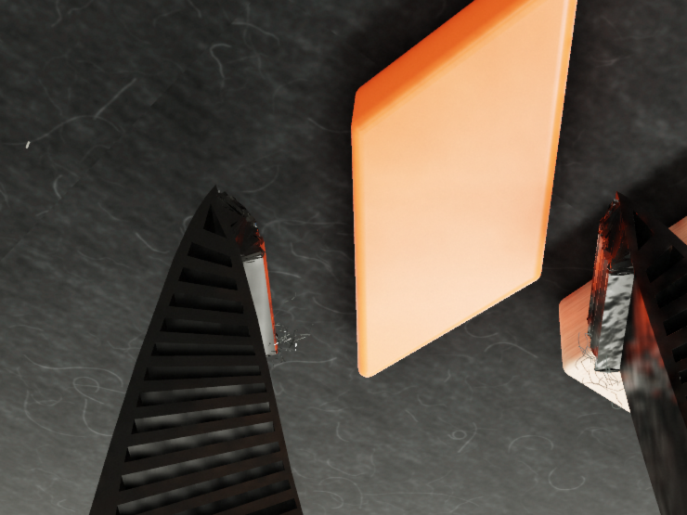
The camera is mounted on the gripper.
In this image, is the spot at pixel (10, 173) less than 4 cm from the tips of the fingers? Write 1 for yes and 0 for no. 0
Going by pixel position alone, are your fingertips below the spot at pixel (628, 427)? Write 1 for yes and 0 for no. 0
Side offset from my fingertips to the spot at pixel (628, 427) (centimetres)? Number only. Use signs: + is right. +2.9
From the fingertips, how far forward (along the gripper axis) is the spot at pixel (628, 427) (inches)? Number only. 0.3
